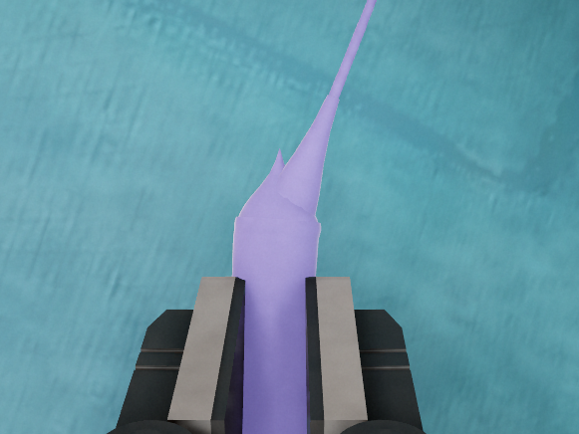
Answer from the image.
How far away from the viewer does the purple strip at x=307, y=177 sit?
Answer:
about 143 millimeters
what is distance between point x=186, y=357 and the purple strip at x=307, y=177
Answer:
about 35 millimeters
Estimate the camera's range to point x=218, y=314.
Answer:
about 133 millimeters
Roughly how far is point x=277, y=419 from point x=319, y=363 in the actual scene?
Answer:
about 19 millimeters
From the camera, how far is point x=186, y=357?
Answer:
about 123 millimeters
